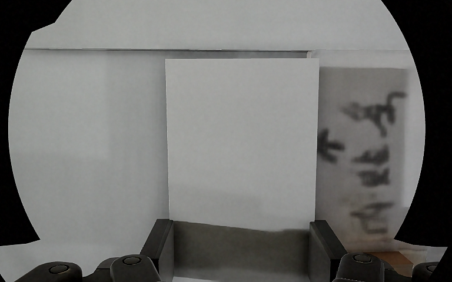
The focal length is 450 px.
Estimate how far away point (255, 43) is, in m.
0.180
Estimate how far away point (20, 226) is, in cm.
1.6
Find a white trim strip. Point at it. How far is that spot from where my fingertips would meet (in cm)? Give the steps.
Where the fingertips would meet: pixel (241, 241), depth ≈ 17.6 cm
White trim strip: pixel (239, 151), depth ≈ 16.3 cm
Forward = object depth − fingertip depth = 16.3 − 17.6 = -1.3 cm
Right of the fingertips ≈ -0.1 cm
Down from the fingertips ≈ -3.5 cm
Distance = √(forward² + right² + down²) = √((-1.3)² + (-0.1)² + (-3.5)²) = 3.7 cm
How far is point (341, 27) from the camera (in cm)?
18.4
